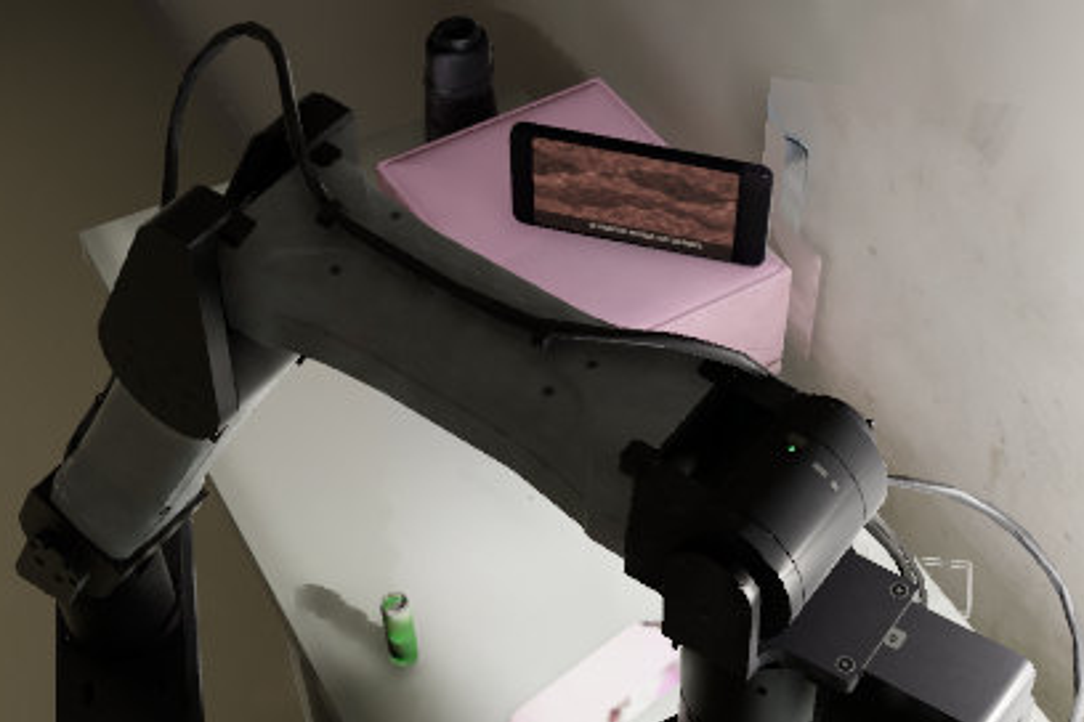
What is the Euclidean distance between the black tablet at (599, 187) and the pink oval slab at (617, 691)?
0.309 m
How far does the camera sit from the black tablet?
1.100 m
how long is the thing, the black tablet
0.163 m
